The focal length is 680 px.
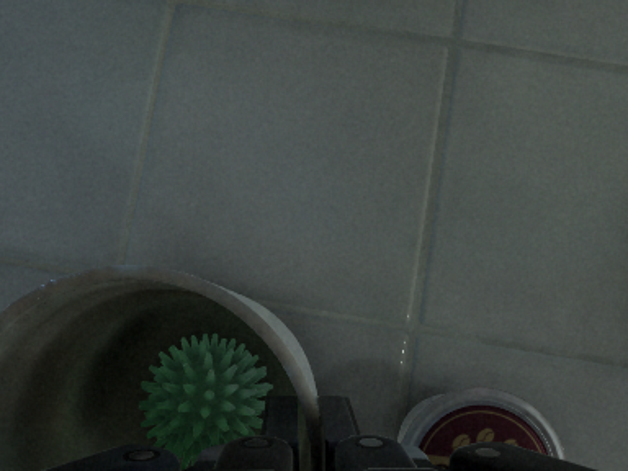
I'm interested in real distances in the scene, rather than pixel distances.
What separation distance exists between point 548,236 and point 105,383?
0.169m

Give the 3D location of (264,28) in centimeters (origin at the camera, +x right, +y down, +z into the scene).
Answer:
(-1.9, -8.1, 26.6)

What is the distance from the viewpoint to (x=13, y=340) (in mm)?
153

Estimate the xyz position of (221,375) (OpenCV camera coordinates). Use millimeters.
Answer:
(-28, 42, 204)

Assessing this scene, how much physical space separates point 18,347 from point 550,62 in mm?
215

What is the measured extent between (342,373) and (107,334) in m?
0.086

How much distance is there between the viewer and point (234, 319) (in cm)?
23.2

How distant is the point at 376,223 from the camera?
0.258 meters

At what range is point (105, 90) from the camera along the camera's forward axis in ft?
0.856

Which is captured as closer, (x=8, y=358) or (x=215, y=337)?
(x=8, y=358)

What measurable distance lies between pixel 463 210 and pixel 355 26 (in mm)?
83

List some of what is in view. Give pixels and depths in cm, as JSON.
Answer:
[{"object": "green spiky ball", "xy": [221, 388], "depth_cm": 20.2}]

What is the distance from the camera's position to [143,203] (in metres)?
0.256

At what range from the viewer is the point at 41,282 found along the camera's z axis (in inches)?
9.90

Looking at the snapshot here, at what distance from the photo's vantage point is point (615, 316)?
256 mm

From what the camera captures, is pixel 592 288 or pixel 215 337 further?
pixel 592 288

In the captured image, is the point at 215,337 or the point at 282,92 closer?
the point at 215,337

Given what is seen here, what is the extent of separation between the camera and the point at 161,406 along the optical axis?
0.196m
